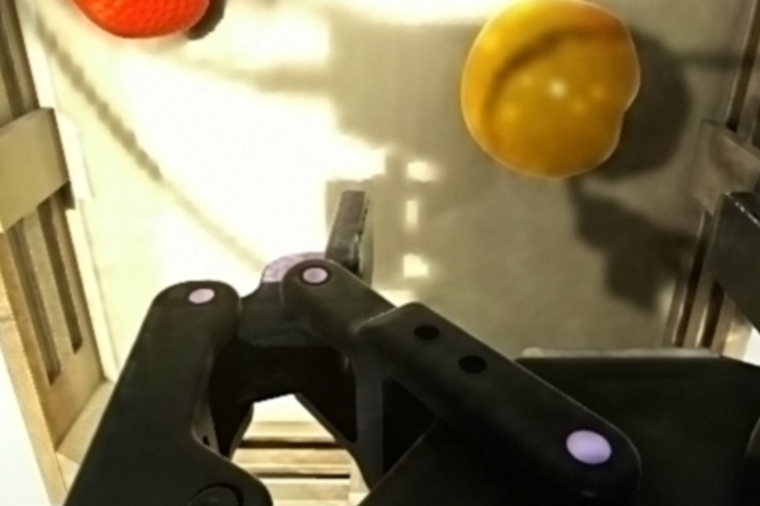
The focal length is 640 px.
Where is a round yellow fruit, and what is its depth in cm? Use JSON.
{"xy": [535, 64], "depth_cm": 19.0}
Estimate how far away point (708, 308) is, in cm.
25.7
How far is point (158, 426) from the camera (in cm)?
7.9
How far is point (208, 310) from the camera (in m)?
0.102
